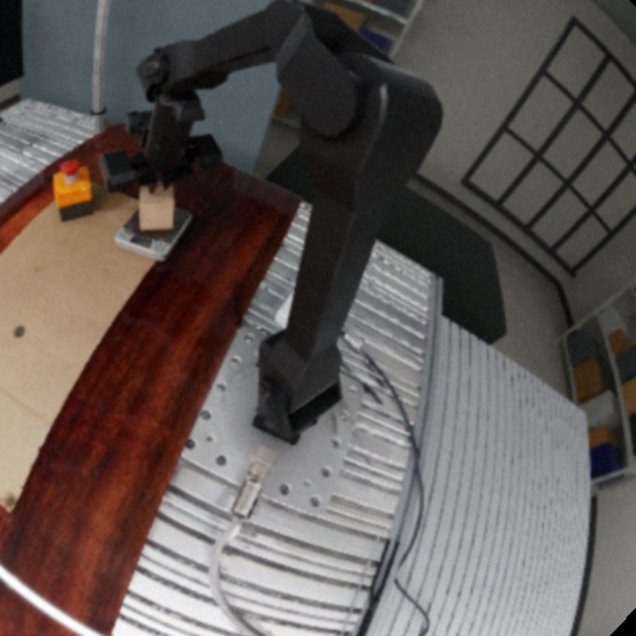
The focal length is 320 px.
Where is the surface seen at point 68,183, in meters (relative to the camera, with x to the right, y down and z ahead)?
(-0.444, -0.243, 0.413)

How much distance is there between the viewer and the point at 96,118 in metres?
0.591

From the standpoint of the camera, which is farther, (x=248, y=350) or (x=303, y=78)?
(x=248, y=350)

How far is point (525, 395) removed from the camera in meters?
0.849

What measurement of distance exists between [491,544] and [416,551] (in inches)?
9.00

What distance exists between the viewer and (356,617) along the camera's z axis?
31.3 centimetres

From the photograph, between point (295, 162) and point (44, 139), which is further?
point (295, 162)

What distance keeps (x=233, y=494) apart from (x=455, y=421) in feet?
1.832

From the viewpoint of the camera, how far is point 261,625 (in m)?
0.271

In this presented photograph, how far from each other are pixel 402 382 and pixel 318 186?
449 mm

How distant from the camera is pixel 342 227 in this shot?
0.189 meters

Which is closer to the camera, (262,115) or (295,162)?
(262,115)

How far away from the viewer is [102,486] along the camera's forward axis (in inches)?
11.36

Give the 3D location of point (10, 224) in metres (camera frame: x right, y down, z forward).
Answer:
(-0.595, -0.182, 0.394)

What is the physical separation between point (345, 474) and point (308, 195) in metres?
0.722

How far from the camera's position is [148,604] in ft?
0.773

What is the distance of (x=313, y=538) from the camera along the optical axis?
36.4 centimetres
